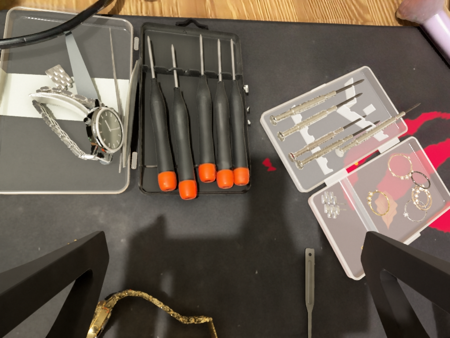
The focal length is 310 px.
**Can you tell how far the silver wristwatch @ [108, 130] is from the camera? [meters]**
roughly 0.186 m

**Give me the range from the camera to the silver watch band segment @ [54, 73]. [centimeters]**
roughly 20.1 cm

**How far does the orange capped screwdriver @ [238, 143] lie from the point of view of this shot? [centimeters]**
roughly 21.3 cm

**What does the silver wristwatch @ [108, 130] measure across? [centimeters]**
roughly 3.1 cm

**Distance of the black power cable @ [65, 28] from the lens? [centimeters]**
roughly 19.7 cm

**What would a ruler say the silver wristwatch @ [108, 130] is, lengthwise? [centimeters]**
roughly 5.5 cm

